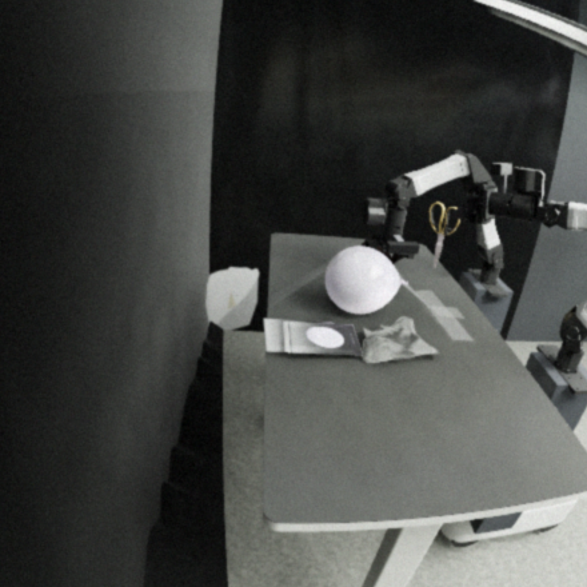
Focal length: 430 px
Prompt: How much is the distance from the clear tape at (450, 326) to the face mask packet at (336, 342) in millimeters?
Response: 335 mm

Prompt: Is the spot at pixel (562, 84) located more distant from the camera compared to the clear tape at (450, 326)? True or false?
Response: true

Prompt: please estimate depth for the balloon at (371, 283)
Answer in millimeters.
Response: 978 mm

